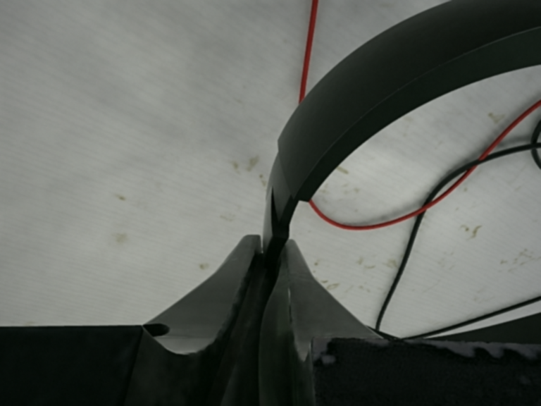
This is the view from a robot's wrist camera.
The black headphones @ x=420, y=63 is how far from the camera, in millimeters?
92 millimeters.
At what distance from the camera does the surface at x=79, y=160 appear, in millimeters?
Estimated at 237 millimeters.
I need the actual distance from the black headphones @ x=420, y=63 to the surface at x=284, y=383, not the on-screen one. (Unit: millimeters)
It comes to 65 millimeters.
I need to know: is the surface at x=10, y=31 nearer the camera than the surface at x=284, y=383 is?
No.
